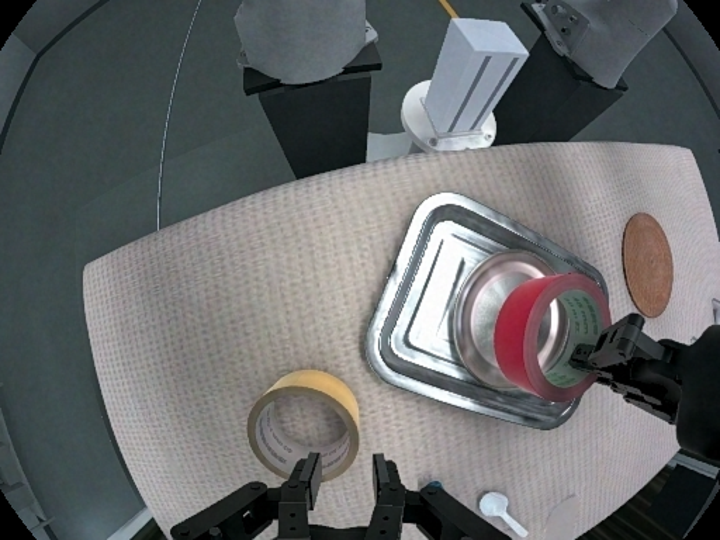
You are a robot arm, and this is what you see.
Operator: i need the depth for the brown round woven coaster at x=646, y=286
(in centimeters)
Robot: around 26.5 cm
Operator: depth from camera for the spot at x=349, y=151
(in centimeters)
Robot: around 48.0 cm
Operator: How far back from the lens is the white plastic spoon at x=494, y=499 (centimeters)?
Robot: around 23.9 cm
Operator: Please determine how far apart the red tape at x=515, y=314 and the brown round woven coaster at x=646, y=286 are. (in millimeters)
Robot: around 293 mm
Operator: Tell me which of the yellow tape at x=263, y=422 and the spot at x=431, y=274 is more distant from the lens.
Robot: the spot at x=431, y=274
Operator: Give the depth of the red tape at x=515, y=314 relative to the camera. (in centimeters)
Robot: around 19.5 cm
